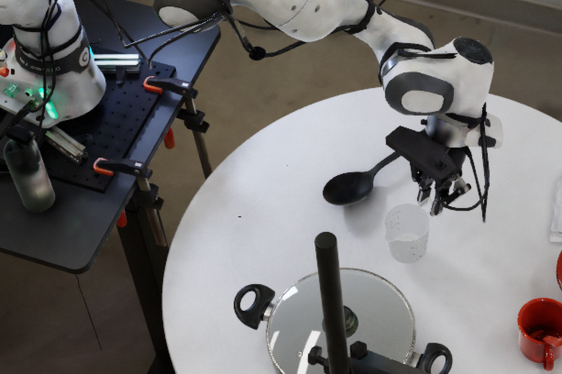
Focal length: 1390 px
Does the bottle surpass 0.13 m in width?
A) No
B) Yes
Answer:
A
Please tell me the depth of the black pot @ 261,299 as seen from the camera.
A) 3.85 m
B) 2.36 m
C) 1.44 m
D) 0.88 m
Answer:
B
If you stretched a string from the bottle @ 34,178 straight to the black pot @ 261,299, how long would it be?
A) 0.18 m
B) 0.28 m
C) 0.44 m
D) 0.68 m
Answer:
C
